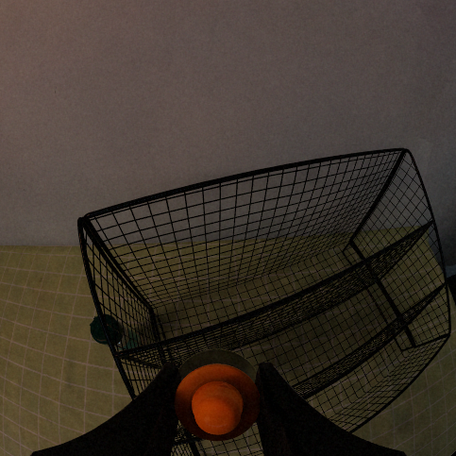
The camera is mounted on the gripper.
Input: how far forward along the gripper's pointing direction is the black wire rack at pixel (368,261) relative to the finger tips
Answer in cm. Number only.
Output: 8.4
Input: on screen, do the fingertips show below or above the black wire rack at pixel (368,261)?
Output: below
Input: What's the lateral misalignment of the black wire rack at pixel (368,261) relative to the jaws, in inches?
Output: right by 5.0
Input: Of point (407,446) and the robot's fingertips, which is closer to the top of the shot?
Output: the robot's fingertips
